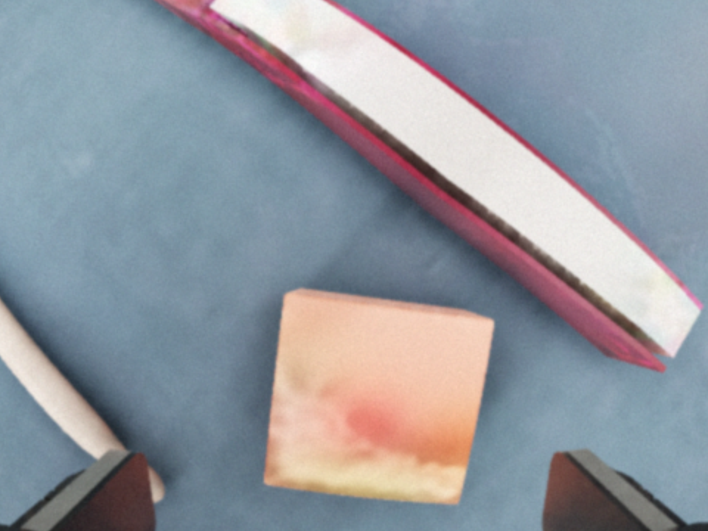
Along the camera's viewing axis, the orange block at 406,365 is 129 mm out.
The estimated depth of the dark red folded fan at 413,120 from the camera is 141 mm.
Looking through the camera, point 428,95 is about 141 mm away.
Measured from the camera, point 407,331 is 130 mm away.
Straight-line distance, the dark red folded fan at 413,120 to the orange block at 406,365: 71 mm.
Of point 648,366 and point 31,530, the shallower in depth is point 31,530.
Seen from the camera, point 449,438 lies at a depth of 129 mm.
